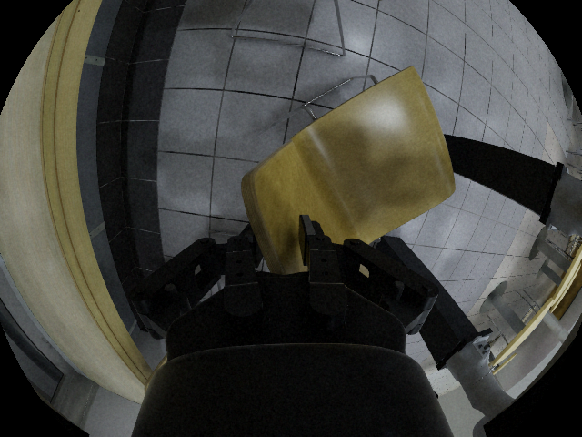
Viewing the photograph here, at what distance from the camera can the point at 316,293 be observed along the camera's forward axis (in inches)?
2.56

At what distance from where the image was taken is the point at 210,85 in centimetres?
74.5

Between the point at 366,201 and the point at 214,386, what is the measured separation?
0.563 metres

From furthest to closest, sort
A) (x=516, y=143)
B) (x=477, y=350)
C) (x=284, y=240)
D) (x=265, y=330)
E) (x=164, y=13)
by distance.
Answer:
(x=516, y=143) → (x=164, y=13) → (x=477, y=350) → (x=284, y=240) → (x=265, y=330)

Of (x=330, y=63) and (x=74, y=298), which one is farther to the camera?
(x=330, y=63)

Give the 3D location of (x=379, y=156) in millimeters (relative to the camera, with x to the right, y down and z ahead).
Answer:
(220, -154, 481)

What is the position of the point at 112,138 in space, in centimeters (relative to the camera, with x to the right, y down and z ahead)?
(-86.1, -38.3, 71.8)

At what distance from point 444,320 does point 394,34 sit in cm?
124.9

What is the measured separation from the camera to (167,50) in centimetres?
63.7

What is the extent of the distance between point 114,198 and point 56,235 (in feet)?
2.676

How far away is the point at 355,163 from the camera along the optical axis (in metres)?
0.492

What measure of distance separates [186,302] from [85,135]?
996 mm

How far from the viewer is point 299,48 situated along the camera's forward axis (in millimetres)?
703

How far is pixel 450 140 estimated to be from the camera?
0.636 metres

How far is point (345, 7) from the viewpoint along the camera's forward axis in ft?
1.989

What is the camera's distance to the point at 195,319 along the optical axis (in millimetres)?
62

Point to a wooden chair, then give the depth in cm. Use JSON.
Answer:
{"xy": [390, 183], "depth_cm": 51.3}

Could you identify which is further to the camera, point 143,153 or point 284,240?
point 143,153
